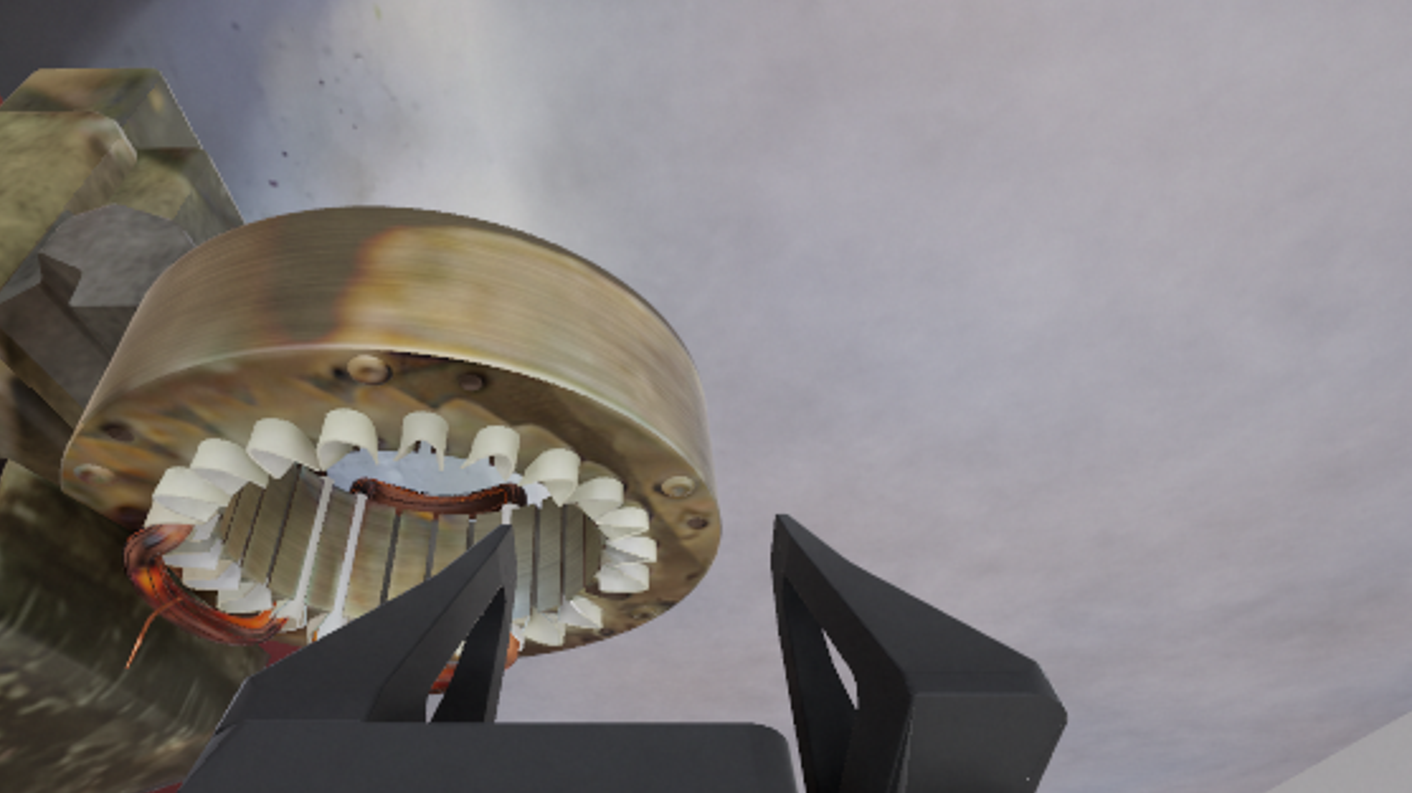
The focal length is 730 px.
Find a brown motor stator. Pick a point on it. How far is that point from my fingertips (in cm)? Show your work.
Where the fingertips would meet: at (643, 542), depth ≈ 16.9 cm
Brown motor stator: at (168, 437), depth ≈ 13.5 cm
Forward = object depth - fingertip depth = 13.5 - 16.9 = -3.4 cm
Right of the fingertips ≈ -8.7 cm
Down from the fingertips ≈ -2.4 cm
Straight-line distance = √(forward² + right² + down²) = √((-3.4)² + (-8.7)² + (-2.4)²) = 9.6 cm
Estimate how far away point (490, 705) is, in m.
0.15
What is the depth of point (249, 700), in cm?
9.1
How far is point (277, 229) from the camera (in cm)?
13.8
